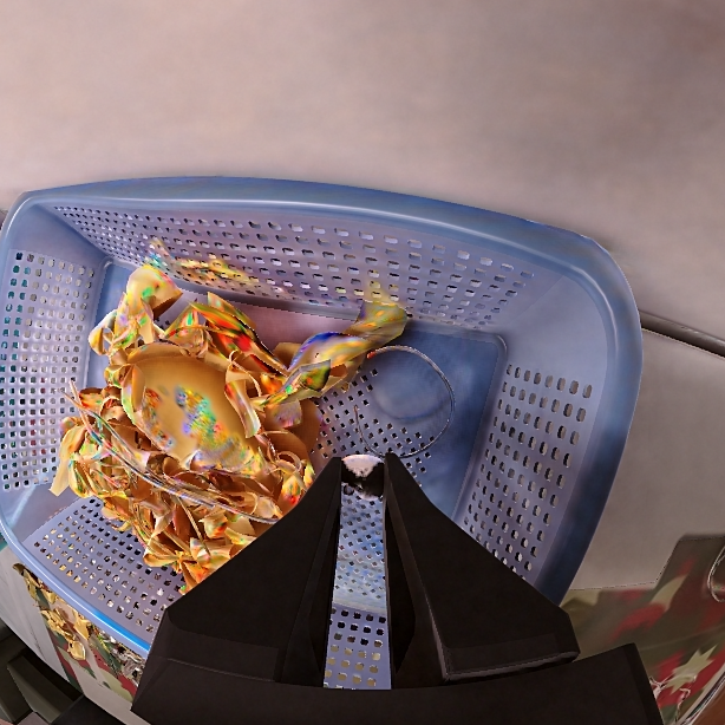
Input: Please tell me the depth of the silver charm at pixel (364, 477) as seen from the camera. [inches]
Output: Along the camera's viewing axis, the silver charm at pixel (364, 477) is 4.2 inches out.
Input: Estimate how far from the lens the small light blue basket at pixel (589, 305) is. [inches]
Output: The small light blue basket at pixel (589, 305) lies at roughly 3.5 inches from the camera.
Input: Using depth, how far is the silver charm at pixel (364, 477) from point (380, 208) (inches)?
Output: Between the silver charm at pixel (364, 477) and point (380, 208), the distance is 3.0 inches.
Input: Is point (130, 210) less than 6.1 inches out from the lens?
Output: Yes
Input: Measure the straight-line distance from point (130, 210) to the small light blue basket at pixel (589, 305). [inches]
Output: A straight line from point (130, 210) to the small light blue basket at pixel (589, 305) would be 6.0 inches long.
